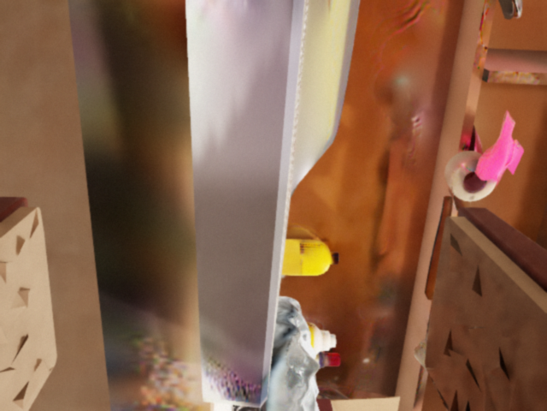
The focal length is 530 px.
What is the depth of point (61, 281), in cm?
109.3
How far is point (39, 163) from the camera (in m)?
0.99
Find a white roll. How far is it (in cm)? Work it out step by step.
Location: (473, 193)
Edge pixels: (453, 156), (485, 196)
Span in pixels = √((485 - 453)² + (196 - 156)²) = 51 px
True span ≈ 7.8 cm
Depth = focal length × true span / span in pixels = 530 × 7.8 / 51 = 81.1 cm
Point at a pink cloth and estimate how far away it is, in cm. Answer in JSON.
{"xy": [507, 154], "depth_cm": 80.5}
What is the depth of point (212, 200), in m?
0.09
